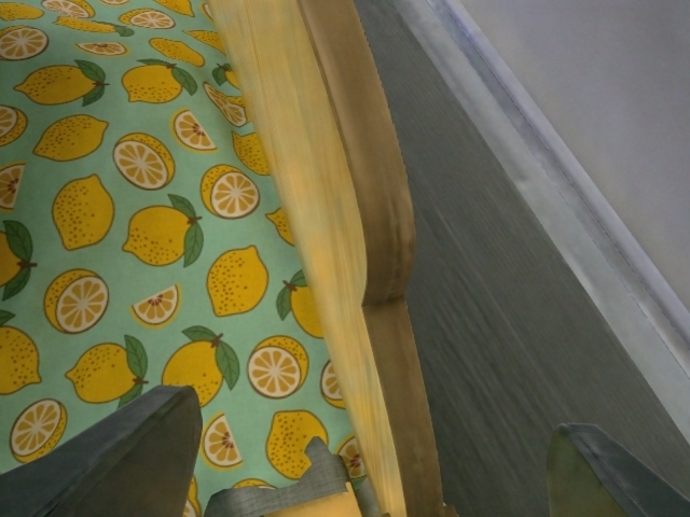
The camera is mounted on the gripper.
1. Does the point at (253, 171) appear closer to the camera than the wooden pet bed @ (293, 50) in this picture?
No.
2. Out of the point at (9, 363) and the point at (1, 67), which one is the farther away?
The point at (1, 67).
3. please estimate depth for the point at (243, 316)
314 millimeters.
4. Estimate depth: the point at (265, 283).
319 millimeters.
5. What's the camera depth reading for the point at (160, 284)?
312 millimeters.
